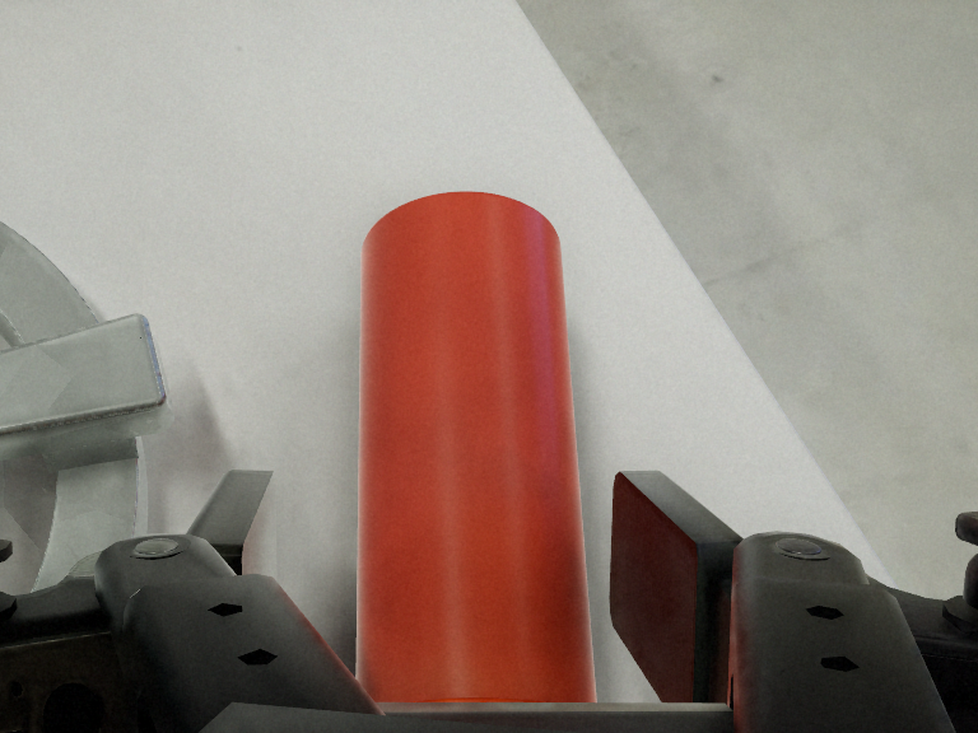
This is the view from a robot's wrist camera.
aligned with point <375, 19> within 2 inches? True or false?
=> false
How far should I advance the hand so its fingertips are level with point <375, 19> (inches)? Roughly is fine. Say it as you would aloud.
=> four inches
